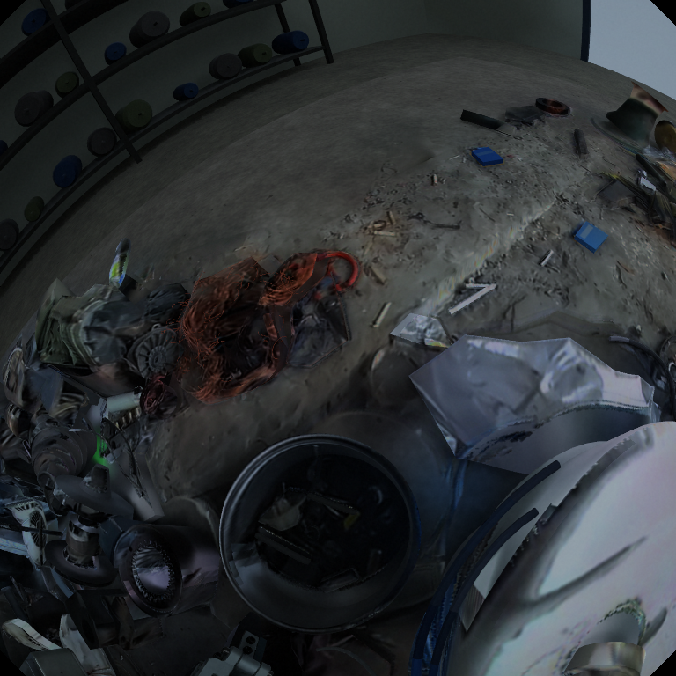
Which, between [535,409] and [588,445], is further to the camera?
[535,409]

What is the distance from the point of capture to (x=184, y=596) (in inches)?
8.79

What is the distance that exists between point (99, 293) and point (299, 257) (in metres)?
0.308

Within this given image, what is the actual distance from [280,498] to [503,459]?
0.226m

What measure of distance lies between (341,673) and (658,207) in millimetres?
949

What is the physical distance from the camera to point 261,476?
0.919 ft

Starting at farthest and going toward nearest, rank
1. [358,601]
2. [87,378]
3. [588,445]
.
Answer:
[87,378] → [358,601] → [588,445]

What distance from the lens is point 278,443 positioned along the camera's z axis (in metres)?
0.268

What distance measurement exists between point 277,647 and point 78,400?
446 mm

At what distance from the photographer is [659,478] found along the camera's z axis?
0.089 m

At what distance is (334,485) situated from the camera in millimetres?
287

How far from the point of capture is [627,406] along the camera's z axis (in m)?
0.207

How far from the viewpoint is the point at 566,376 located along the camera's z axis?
258 mm

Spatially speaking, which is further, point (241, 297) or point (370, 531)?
point (241, 297)

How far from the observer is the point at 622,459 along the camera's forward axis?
10.6 cm

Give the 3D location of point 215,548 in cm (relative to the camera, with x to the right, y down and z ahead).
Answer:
(-15.3, 26.3, 31.5)

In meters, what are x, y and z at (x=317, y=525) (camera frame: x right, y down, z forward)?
(-0.020, 0.181, 0.269)
